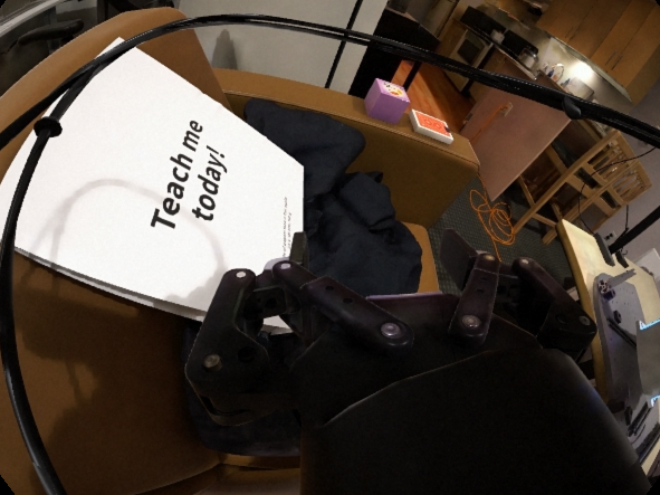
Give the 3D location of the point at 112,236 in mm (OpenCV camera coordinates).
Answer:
(-146, -7, 147)

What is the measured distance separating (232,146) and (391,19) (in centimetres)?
172.7

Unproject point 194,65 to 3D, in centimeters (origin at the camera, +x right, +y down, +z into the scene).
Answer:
(-19.4, -25.9, 30.6)

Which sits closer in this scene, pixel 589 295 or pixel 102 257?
pixel 102 257

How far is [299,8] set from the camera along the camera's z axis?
3.744 feet

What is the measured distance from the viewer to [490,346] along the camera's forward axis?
0.234 feet

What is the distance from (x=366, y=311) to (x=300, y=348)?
0.822 ft

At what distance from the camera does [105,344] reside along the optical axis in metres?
0.171

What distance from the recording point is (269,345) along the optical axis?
296 millimetres

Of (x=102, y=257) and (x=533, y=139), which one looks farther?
(x=533, y=139)

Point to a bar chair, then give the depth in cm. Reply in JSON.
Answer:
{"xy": [565, 159], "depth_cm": 127.5}

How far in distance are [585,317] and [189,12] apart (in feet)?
6.460

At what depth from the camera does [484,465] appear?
0.024m

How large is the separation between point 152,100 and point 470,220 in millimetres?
1757

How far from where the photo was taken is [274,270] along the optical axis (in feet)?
0.374

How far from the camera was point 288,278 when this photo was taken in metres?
0.107

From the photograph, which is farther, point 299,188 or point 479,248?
point 479,248

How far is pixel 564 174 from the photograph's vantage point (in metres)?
1.280
